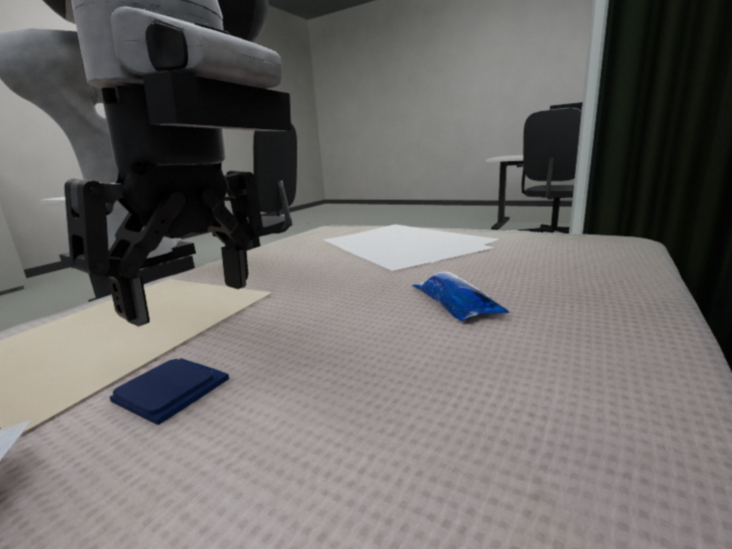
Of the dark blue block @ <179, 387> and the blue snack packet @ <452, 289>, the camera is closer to the dark blue block.
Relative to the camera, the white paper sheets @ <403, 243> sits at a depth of 75 cm.
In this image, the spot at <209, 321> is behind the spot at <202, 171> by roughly 15 cm.
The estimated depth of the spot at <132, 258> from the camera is 26 cm.
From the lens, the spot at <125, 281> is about 26 cm away.
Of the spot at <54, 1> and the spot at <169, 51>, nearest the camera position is the spot at <169, 51>.
